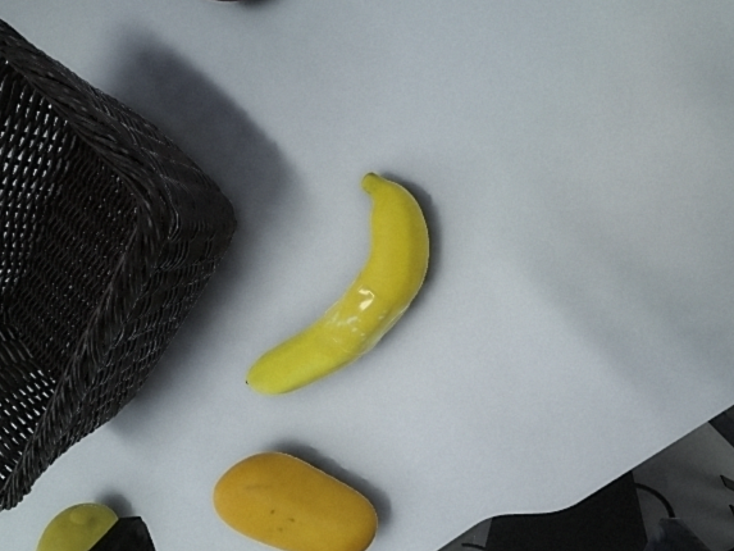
> Using depth, how far is the yellow banana at 292,361 from the orange yellow mango at 290,492?
[A] 132 mm
[B] 93 mm
[B]
> Between the spot at pixel 652,167 and the spot at pixel 497,464, what's the distance?
[A] 99 mm
[B] 199 mm
[B]
> Give me the direct distance from the spot at pixel 19,327 to the spot at pixel 504,277.
[A] 196 mm
[B] 918 mm
[C] 90 mm
[D] 424 mm
[D]
> Could you estimate how far the yellow banana at 292,361 is from the camera?
[A] 190 mm
[B] 486 mm
[C] 304 mm
[D] 776 mm
[C]
> What is the distance between the camera and the spot at pixel 19,327?
[A] 440 mm
[B] 723 mm
[A]
> Work out which of the orange yellow mango at 290,492 and the spot at pixel 588,329 is closer to the camera.
[A] the spot at pixel 588,329
[B] the orange yellow mango at 290,492
[A]
